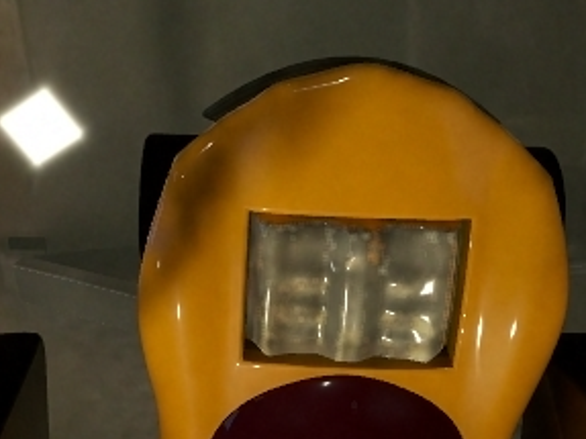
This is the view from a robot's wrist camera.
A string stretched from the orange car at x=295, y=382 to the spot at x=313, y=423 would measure 3 millimetres.
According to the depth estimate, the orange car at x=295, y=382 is 78 millimetres from the camera.
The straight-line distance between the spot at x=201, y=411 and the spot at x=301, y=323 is 10 millimetres.
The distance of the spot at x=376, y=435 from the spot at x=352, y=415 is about 2 millimetres.
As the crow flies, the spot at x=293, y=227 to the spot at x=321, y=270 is 4 millimetres.
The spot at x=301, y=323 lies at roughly 77 millimetres from the camera.
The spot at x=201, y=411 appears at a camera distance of 79 millimetres.
